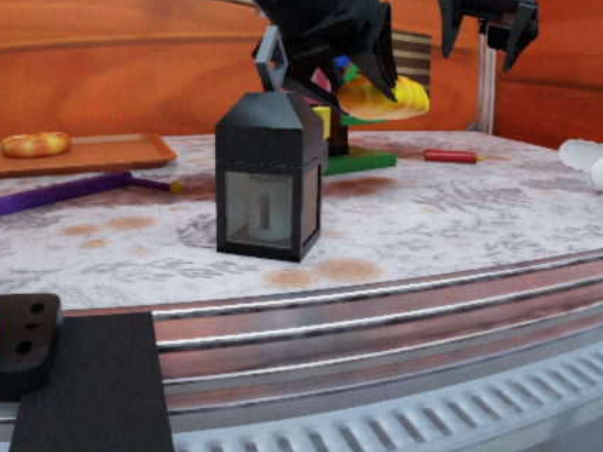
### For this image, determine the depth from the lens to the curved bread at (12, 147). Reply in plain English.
Roughly 64.1 centimeters.

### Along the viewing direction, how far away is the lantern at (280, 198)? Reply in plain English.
I'd estimate 31.6 centimeters.

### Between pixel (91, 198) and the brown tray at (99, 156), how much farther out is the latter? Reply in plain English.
Just about 21.5 centimeters.

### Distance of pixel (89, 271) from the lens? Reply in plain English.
29.4 centimeters or so.

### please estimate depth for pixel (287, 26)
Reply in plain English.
I'd estimate 36.9 centimeters.

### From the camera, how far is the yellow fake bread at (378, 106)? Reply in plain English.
About 41.7 centimeters from the camera.

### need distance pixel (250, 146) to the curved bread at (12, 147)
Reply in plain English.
Best guess: 50.1 centimeters.

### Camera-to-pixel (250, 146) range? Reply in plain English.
It's about 30.9 centimeters away.

